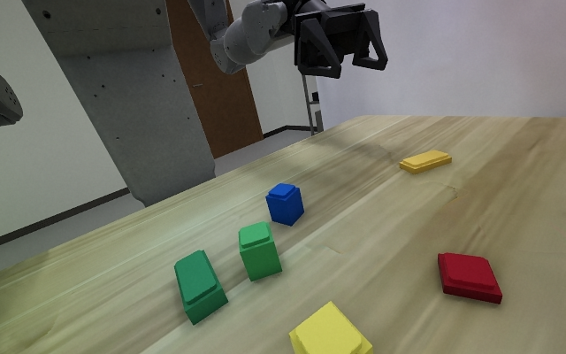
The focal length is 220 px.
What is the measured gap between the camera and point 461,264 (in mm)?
168

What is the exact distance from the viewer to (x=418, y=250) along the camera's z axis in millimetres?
204

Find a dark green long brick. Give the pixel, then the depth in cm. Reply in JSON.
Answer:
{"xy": [196, 283], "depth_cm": 19.3}

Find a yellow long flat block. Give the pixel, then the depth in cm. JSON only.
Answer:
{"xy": [422, 160], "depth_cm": 32.8}

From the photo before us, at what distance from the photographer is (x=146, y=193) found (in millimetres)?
464

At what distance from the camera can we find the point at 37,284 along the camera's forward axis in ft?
0.915

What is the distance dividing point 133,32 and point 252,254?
0.437 m

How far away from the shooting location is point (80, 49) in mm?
359

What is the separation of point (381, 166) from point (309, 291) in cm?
25.4

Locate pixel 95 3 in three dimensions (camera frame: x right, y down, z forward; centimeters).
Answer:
(-28.0, -25.9, 33.3)

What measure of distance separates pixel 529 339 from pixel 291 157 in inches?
16.23

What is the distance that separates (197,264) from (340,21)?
33.5 centimetres

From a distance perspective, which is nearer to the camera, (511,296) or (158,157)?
(511,296)

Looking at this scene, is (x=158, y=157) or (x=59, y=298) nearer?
(x=59, y=298)

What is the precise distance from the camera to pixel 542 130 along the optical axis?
364mm

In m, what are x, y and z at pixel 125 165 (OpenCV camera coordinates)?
(-0.306, -0.021, 0.432)

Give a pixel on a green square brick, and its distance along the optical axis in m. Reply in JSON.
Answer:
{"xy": [256, 257], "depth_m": 0.202}

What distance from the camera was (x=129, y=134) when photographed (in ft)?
1.396

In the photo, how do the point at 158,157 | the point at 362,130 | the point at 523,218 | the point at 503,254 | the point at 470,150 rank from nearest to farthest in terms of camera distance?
the point at 503,254
the point at 523,218
the point at 470,150
the point at 158,157
the point at 362,130

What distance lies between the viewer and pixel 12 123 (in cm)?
49.7

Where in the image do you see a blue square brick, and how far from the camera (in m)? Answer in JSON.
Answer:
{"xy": [283, 195], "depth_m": 0.263}

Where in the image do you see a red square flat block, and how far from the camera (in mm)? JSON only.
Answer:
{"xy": [468, 283], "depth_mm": 156}
